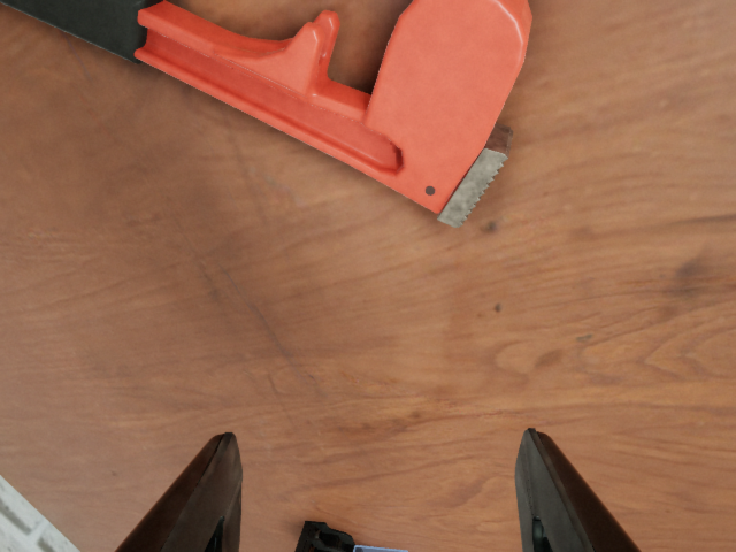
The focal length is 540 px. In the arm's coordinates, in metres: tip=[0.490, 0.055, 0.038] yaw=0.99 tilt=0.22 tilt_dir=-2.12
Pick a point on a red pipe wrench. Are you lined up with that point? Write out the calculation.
Red pipe wrench: pixel (436, 150)
Going straight down, the gripper lands at: (452, 197)
Offset right in the picture ≈ -0.004 m
Offset up in the picture ≈ 0.026 m
Picture right, in the arm's axes = (cos(yaw), sin(yaw)) = (cos(0.99), sin(0.99)) = (0.549, 0.836)
Picture up, in the arm's axes = (-sin(yaw), cos(yaw)) = (-0.836, 0.549)
Move = offset right × picture right + offset up × picture up = -0.004 × (0.549, 0.836) + 0.026 × (-0.836, 0.549) = (-0.024, 0.011) m
Target = tip + move = (0.490, 0.055) + (-0.024, 0.011) = (0.466, 0.066) m
Distance to move = √((-0.024)² + 0.011²) = 0.026 m
Lined up (within 0.02 m)? 0.026 ≥ 0.02, so no
